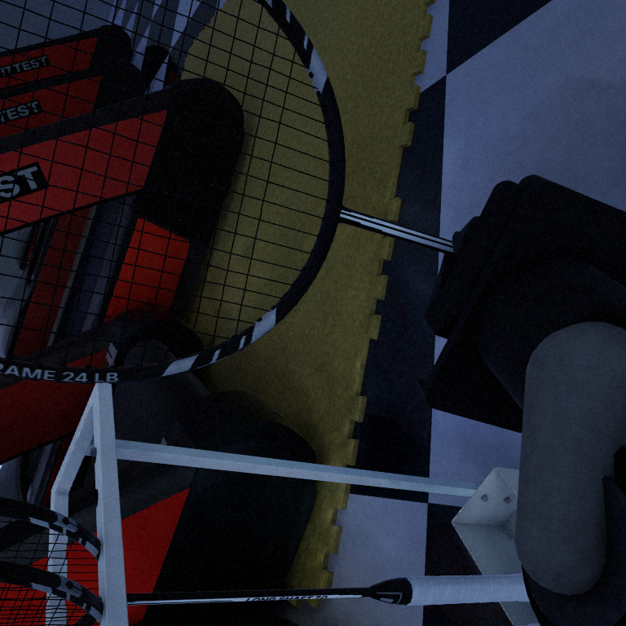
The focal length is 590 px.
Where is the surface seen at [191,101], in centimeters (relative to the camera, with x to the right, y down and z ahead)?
(-37.8, -65.5, 183.3)

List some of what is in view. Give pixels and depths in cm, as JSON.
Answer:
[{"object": "black racket", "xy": [325, 96], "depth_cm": 27.1}, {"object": "white racket rack", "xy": [498, 504], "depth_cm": 77.5}]

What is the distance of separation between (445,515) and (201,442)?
419mm

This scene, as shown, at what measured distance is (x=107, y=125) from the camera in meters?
1.75

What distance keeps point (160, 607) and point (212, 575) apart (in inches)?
3.96

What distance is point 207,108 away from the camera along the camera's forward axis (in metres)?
1.86

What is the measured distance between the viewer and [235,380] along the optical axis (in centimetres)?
163.6

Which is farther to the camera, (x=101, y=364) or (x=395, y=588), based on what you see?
(x=101, y=364)

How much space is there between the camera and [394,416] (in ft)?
3.46

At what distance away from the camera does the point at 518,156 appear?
942 millimetres

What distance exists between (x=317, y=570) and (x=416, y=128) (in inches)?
35.03

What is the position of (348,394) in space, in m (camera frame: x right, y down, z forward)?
(0.070, 0.162, 1.167)

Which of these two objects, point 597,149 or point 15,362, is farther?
point 597,149

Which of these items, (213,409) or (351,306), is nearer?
(213,409)

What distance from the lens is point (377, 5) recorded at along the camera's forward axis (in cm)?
143.0

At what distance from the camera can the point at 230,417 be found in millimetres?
1069

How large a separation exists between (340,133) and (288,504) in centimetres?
94.5

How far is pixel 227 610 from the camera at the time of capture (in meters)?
1.10
